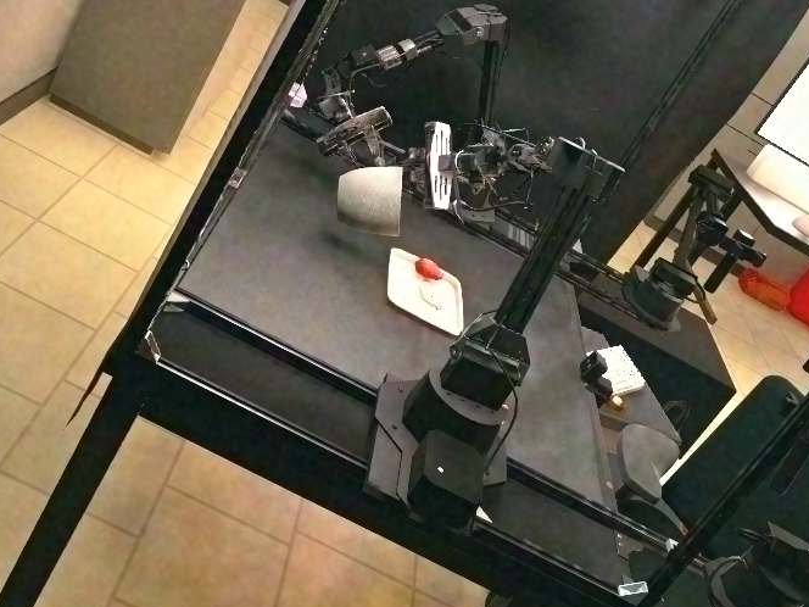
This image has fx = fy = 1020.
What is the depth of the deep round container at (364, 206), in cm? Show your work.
Real span ≈ 11.4 cm
Edge pixels: (367, 232), (370, 167)
Span in pixels = sqrt((370 - 367)^2 + (232 - 167)^2) = 65 px
Depth = focal length * real span / span in pixels = 1020 * 11.4 / 65 = 178.9 cm
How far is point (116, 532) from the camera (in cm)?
204.2
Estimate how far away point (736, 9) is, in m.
2.232
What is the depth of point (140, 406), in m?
1.294
